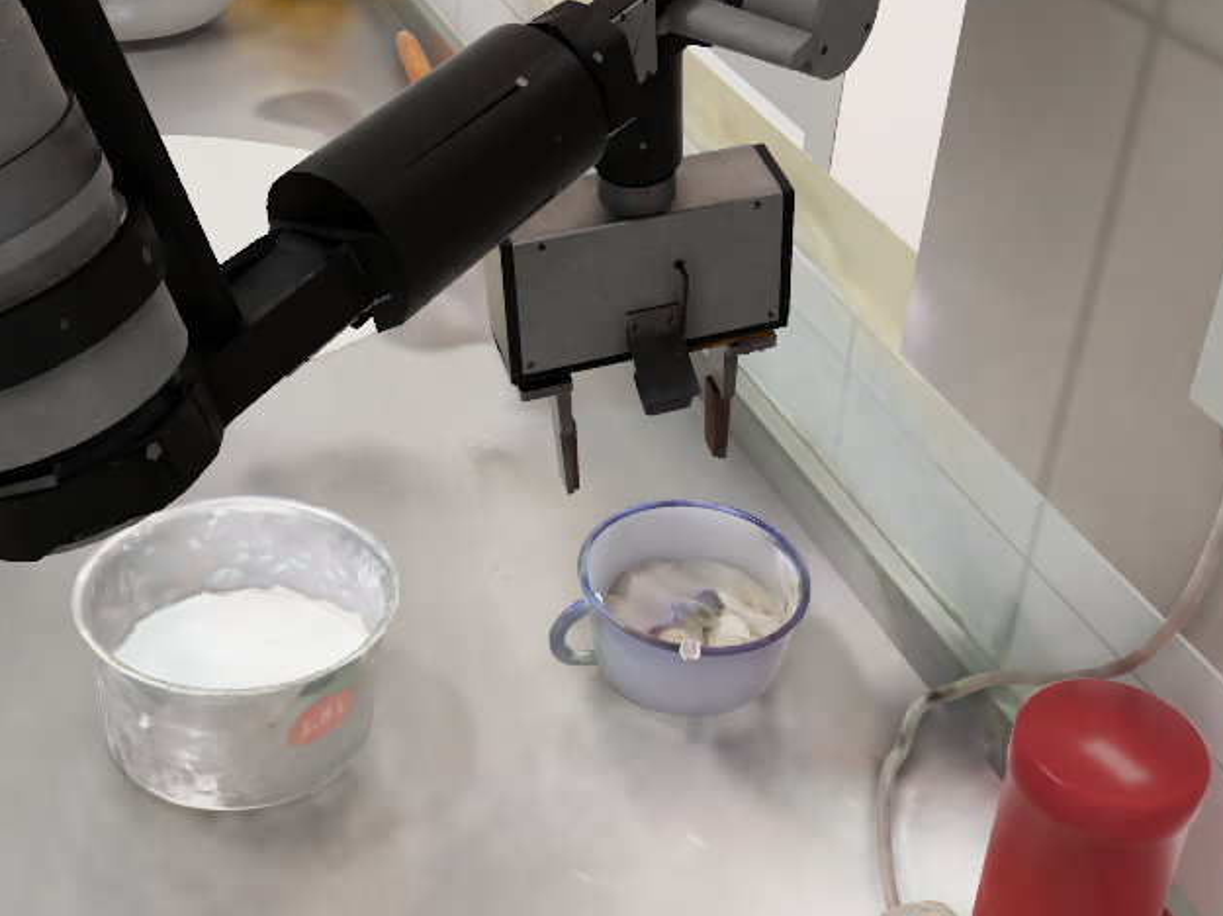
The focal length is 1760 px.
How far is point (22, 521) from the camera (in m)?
0.478
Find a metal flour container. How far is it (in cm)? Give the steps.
Position in the image: (179, 611)
Endpoints: (234, 495), (234, 809)
Apparent size = 809 - 495 = 314 px
True size ~ 17.0 cm
Distance = focal length * true size / apparent size = 1760 * 17.0 / 314 = 95.3 cm
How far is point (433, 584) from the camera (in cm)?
105.0
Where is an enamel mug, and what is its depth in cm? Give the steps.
Position in the image: (656, 568)
Endpoints: (577, 556), (784, 651)
Apparent size = sqrt((784 - 577)**2 + (651 - 556)**2) = 228 px
True size ~ 12.6 cm
Distance = focal length * true size / apparent size = 1760 * 12.6 / 228 = 97.3 cm
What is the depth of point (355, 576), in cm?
94.5
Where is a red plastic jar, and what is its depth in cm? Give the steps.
Position in the image: (1067, 883)
Endpoints: (994, 823), (1171, 882)
Apparent size = sqrt((1171 - 994)**2 + (882 - 823)**2) = 187 px
True size ~ 8.2 cm
Distance = focal length * true size / apparent size = 1760 * 8.2 / 187 = 77.2 cm
